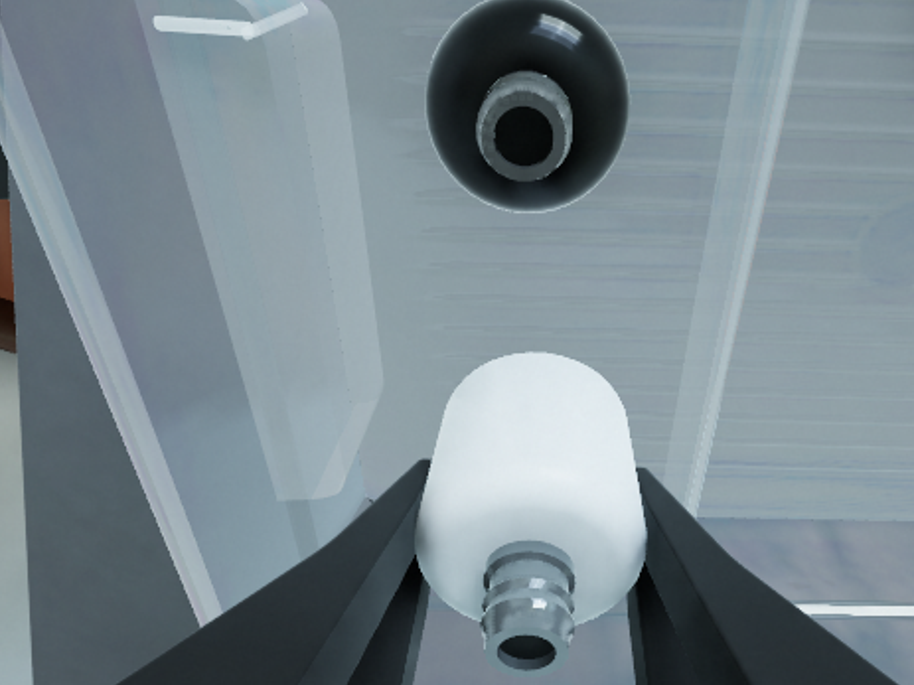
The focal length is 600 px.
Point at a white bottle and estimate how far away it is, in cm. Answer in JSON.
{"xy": [496, 522], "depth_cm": 8.1}
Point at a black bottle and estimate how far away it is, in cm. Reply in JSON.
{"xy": [498, 133], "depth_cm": 7.6}
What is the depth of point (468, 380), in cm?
10.6
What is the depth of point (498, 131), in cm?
7.6
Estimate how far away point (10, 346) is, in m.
0.884
